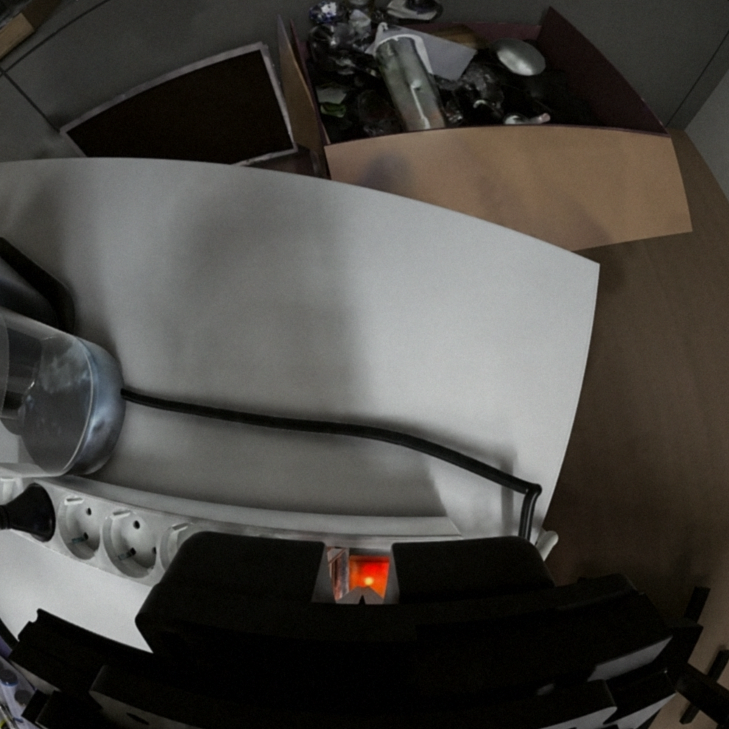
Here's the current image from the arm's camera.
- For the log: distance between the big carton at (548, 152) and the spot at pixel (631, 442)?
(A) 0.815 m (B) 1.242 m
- A
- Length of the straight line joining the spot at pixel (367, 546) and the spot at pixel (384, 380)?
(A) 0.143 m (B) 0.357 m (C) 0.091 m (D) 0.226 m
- C
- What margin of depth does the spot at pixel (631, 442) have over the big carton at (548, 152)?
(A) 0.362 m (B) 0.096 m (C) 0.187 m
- A
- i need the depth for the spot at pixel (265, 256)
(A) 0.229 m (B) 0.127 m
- A
